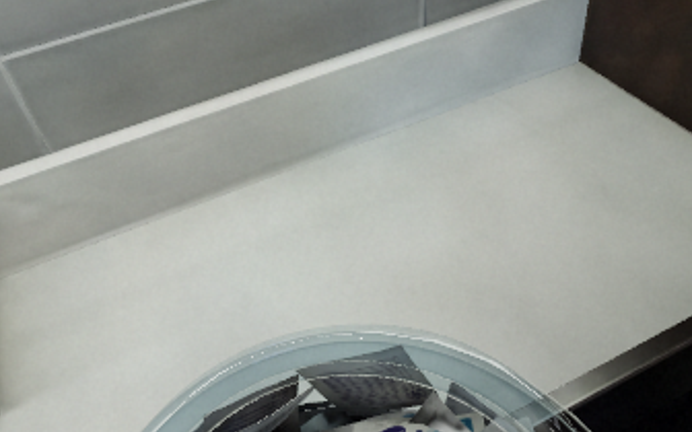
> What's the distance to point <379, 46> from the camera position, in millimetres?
651 millimeters
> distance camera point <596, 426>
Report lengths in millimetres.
501 millimeters
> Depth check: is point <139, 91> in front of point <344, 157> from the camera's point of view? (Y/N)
Y
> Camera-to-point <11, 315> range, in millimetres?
557 millimeters
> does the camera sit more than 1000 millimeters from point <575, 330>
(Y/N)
N
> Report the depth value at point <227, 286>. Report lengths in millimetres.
565 millimeters
